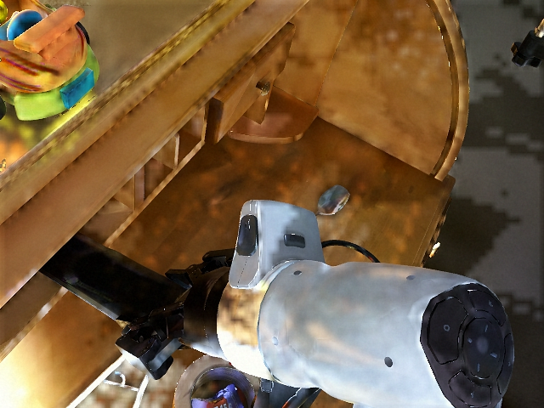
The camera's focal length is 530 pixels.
The point at (332, 291) closer than 30 inches to the lens? Reply YES or NO. Answer: YES.
From where the camera sits, does the point at (249, 79) lie nearer than the point at (38, 78)? Reply YES or NO. Answer: NO.
What distance separates the white clothes hanger near (121, 359) from the camera? [inches] Answer: About 26.7 inches.
Tell me the distance from the viewpoint to the point at (276, 321). [inches] Answer: About 13.2 inches.
which is deeper the point at (529, 221) or the point at (161, 303) Answer: The point at (529, 221).
Estimate the distance between the camera and the point at (489, 286). [inches] Answer: About 69.9 inches.
Distance of the white clothes hanger near (121, 359) relative to the point at (332, 291)? [inches] Answer: About 18.1 inches.
